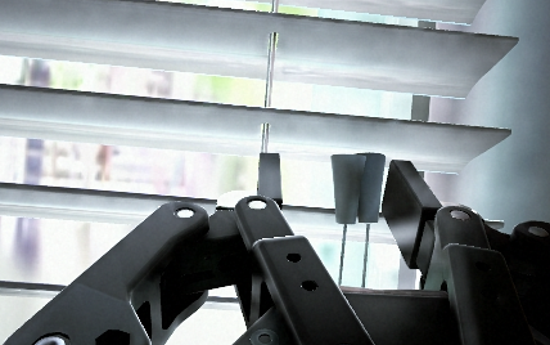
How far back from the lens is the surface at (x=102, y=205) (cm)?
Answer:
Around 22.1cm.
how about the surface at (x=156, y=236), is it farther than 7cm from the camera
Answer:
Yes.
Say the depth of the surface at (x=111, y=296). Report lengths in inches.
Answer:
Around 3.3in.
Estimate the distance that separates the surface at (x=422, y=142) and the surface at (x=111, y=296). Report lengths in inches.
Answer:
Around 7.2in.
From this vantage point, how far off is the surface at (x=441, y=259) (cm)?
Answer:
Around 10.8cm.
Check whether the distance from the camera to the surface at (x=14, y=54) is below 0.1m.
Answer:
No.
